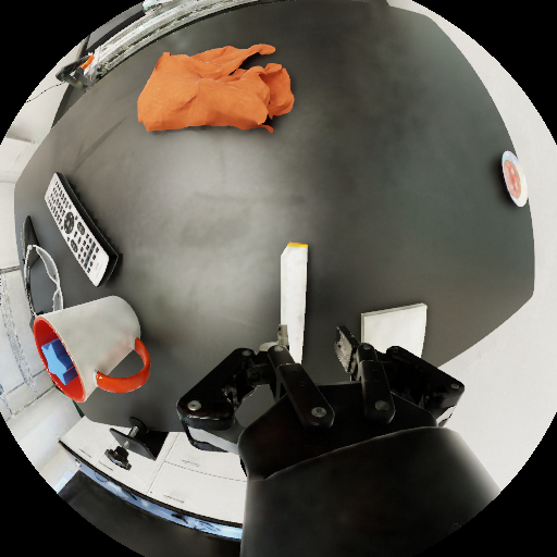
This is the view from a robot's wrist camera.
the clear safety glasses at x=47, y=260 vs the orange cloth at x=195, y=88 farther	clear safety glasses
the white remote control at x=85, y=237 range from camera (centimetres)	17.5
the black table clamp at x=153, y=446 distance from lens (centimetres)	25.1
